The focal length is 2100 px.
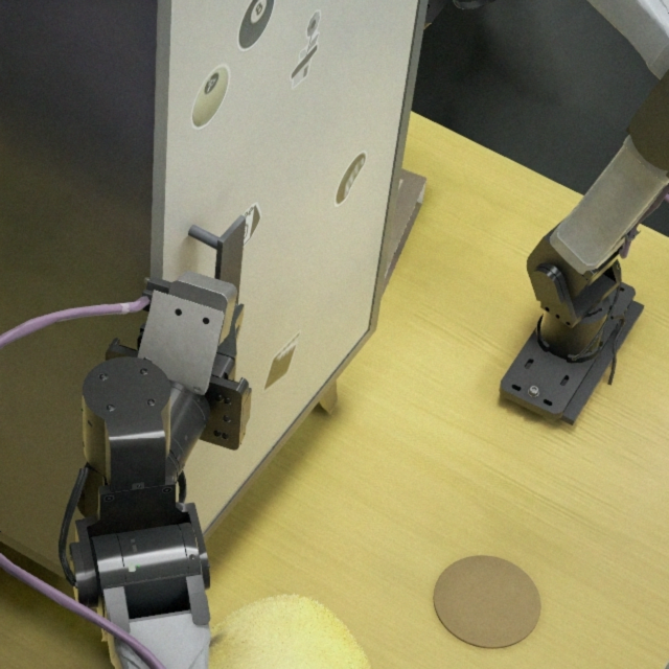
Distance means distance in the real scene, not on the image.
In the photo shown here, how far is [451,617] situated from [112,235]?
0.668 m

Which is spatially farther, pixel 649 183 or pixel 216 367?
pixel 649 183

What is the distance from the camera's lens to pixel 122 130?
1.358 metres

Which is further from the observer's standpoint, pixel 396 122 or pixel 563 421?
pixel 563 421

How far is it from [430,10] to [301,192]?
0.375 metres

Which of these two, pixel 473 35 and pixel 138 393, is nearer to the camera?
pixel 138 393

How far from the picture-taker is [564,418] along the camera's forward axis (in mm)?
2101

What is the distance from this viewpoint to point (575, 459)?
6.875 feet

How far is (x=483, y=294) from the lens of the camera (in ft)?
7.302

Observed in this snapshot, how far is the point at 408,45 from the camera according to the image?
171.6 cm

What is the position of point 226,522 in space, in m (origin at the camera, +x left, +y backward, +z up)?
(0.104, -2.011, -0.179)

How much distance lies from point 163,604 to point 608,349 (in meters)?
0.913

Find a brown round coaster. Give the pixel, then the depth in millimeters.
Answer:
(490, 593), 1980 millimeters

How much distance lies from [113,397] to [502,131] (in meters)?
1.556

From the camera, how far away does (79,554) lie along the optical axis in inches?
53.40

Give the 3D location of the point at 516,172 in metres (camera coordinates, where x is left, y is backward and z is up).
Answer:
(-0.204, -2.345, 0.180)

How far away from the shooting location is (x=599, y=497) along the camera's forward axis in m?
2.068

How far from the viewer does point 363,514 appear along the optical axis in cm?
203.0
